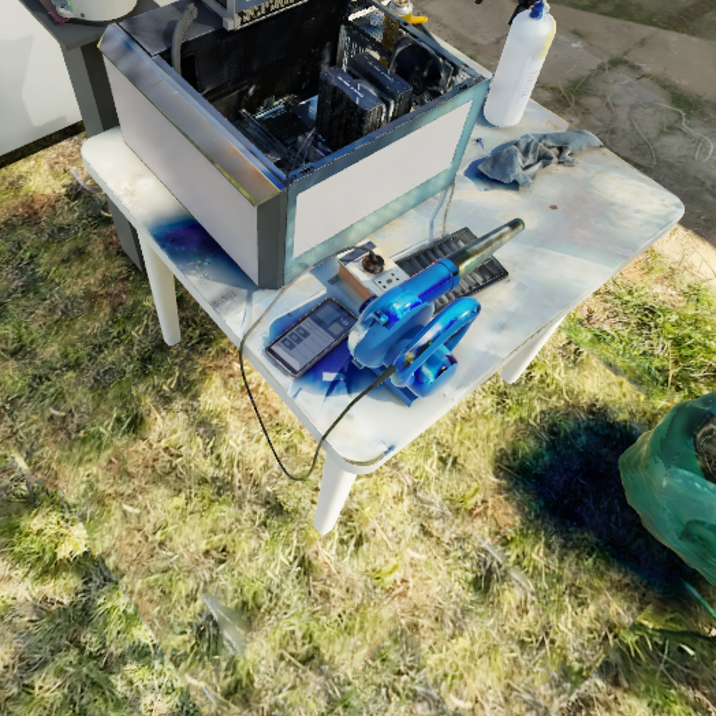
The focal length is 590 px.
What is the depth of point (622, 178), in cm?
118.9
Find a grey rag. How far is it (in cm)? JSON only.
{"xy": [536, 155], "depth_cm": 118.8}
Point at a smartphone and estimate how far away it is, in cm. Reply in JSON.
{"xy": [314, 336], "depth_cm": 98.5}
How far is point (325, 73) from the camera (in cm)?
102.3
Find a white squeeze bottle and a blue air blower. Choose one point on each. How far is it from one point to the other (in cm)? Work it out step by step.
White squeeze bottle: pixel (514, 78), depth ≈ 115.9 cm
Blue air blower: pixel (410, 305), depth ≈ 84.8 cm
Gap in the image plane ≈ 54.7 cm
Depth gap = 115.9 − 84.8 = 31.1 cm
Distance = √(gap in the image plane² + depth gap²) = √(54.7² + 31.1²) = 62.9 cm
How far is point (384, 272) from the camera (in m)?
1.011
